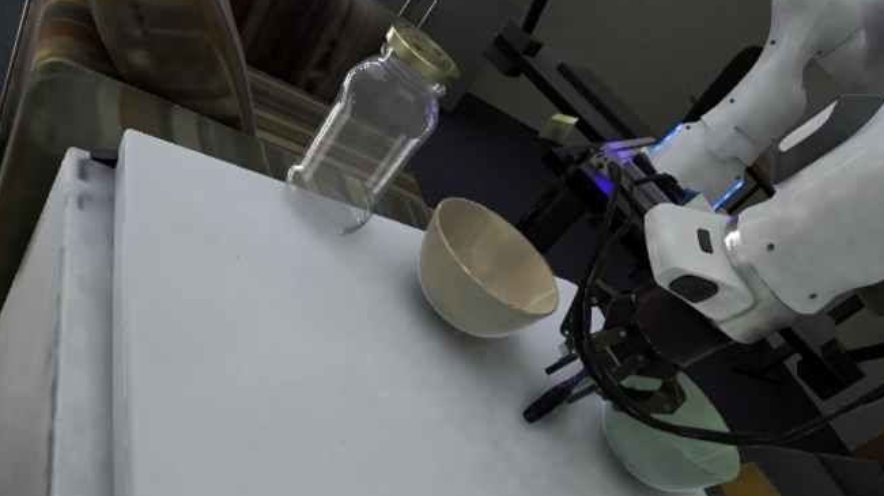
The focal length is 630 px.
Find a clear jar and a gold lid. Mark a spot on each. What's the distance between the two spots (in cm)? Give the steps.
Clear jar: pixel (404, 117), depth ≈ 50.4 cm
Gold lid: pixel (435, 67), depth ≈ 49.0 cm
Difference in the image plane ≈ 4.3 cm
Depth difference = 50.4 - 49.0 = 1.4 cm
Total distance = √(difference in the image plane² + depth difference²) = √(4.3² + 1.4²) = 4.5 cm
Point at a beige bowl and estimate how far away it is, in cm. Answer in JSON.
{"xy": [465, 258], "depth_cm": 66.7}
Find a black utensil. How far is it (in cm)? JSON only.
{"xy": [566, 389], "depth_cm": 63.3}
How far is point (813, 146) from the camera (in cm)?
42.8
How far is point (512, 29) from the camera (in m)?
1.385
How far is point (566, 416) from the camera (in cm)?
63.1
